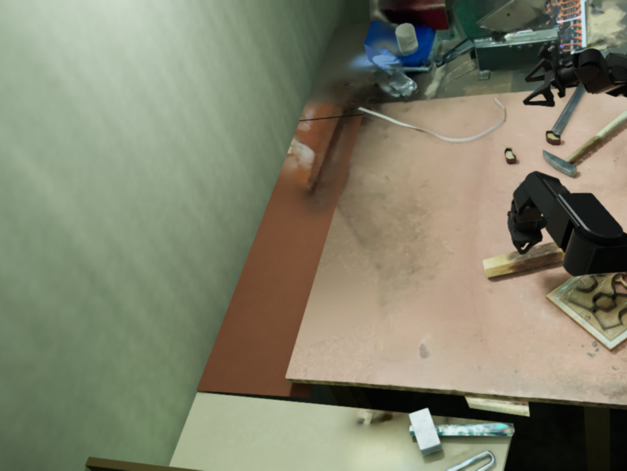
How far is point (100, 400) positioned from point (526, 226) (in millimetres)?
1090

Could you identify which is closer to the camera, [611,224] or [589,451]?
[611,224]

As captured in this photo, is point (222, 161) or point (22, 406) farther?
point (222, 161)

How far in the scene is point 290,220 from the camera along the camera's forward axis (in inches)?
91.48

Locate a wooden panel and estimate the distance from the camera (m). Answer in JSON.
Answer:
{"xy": [594, 302], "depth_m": 1.672}

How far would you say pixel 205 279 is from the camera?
201.8 cm

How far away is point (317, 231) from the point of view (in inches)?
88.49

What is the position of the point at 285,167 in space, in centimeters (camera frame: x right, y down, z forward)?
(-10.3, -25.3, 253.2)

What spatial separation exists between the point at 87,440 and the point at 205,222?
72.5 centimetres

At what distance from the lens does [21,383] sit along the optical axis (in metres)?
1.364

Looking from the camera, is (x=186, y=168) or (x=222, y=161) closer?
(x=186, y=168)

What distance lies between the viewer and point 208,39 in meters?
2.073

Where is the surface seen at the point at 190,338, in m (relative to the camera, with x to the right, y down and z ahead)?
(-0.349, 0.291, 1.935)

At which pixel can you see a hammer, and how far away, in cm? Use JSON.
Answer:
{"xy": [554, 162], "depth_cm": 202.3}

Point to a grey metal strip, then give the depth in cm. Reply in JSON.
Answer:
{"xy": [571, 107], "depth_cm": 219.6}

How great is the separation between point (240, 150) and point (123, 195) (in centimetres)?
63.3

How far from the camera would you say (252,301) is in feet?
6.970

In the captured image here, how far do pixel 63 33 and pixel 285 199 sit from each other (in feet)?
3.480

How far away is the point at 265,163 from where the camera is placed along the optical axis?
2411 millimetres

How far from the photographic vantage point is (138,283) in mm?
1723
